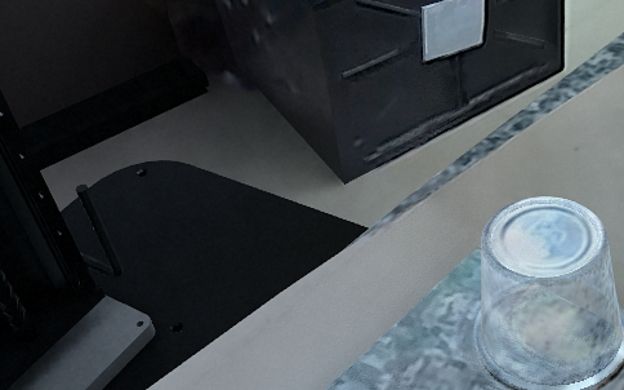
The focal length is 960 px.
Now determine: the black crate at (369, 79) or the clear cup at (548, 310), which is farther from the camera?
black crate
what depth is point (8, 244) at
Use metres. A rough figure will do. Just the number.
0.8
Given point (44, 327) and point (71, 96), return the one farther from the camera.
point (71, 96)
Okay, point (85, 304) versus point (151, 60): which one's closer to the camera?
point (85, 304)
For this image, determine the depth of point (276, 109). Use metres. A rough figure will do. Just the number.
1.6
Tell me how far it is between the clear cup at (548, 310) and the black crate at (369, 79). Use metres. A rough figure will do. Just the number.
1.2
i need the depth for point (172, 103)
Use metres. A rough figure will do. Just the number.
1.7
